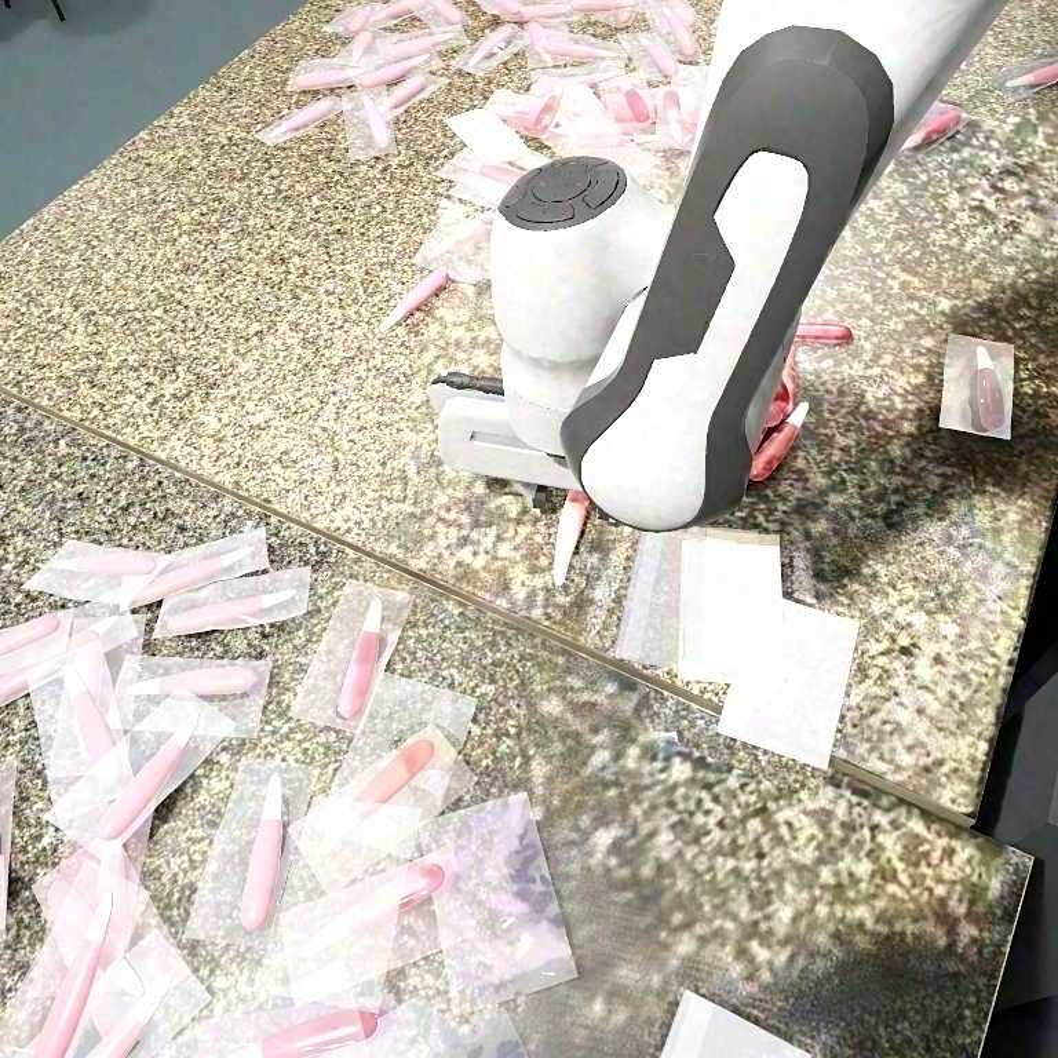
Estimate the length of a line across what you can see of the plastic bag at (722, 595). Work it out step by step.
Actual size ≈ 5.7 cm
Edge pixels: (685, 595), (761, 597)
Size in the image = √((761 - 685)² + (597 - 595)²) = 76 px
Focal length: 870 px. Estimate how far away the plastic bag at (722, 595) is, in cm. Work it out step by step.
Depth = focal length · actual size / size in the image = 870 · 5.7 / 76 = 65.2 cm
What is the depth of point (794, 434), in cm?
74.2
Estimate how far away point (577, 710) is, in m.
0.63
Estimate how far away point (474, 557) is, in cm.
70.6
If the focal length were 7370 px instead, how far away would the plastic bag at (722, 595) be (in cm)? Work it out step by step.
Depth = focal length · actual size / size in the image = 7370 · 5.7 / 76 = 552.8 cm
